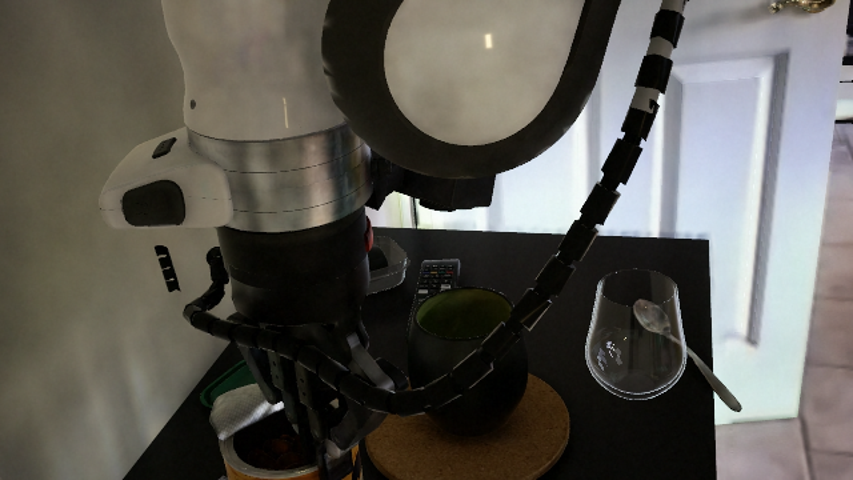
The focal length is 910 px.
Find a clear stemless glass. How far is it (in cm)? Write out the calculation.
Position in the image: (637, 304)
Endpoints: (635, 268), (635, 399)
Span in pixels = 399 − 268 = 131 px
Physical span ≈ 11.9 cm
Depth = focal length × physical span ÷ span in pixels = 910 × 11.9 ÷ 131 = 82.7 cm
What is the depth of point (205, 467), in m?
0.805
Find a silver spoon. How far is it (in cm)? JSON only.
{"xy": [709, 375], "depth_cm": 85.5}
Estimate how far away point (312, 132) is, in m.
0.412
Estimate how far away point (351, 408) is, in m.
0.474
